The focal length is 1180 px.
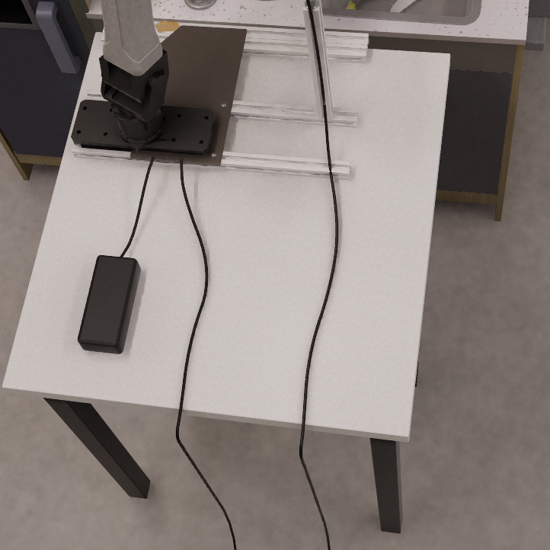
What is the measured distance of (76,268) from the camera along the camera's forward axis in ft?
5.355

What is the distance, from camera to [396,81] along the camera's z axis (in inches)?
67.05

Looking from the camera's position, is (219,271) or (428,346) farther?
(428,346)

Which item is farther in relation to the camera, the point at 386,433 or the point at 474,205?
the point at 474,205

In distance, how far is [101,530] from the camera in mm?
2146

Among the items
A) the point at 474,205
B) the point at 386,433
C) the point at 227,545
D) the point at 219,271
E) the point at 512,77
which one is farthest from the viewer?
the point at 474,205

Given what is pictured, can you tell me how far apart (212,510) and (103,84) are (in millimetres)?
881

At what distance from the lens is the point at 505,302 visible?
7.369 ft

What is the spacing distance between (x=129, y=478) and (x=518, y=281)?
0.819 metres

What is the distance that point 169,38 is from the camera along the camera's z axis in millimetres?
1750

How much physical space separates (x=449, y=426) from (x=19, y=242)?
94.1 cm

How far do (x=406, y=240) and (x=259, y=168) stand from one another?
233 millimetres

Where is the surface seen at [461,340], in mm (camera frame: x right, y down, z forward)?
(347, 123, 2223)

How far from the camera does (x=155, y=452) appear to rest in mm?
2196

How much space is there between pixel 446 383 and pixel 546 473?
0.236 meters

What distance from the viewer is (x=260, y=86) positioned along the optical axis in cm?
172.5

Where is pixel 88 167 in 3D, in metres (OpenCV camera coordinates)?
(-0.269, -0.156, 1.699)

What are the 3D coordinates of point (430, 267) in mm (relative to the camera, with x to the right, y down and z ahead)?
(300, -14, 2291)

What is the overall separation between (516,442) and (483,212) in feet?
1.524

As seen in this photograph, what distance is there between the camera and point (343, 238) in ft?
5.276

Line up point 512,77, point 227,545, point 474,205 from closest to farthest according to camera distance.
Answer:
point 512,77 → point 227,545 → point 474,205

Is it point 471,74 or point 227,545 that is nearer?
point 471,74

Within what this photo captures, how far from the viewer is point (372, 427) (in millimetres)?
1494
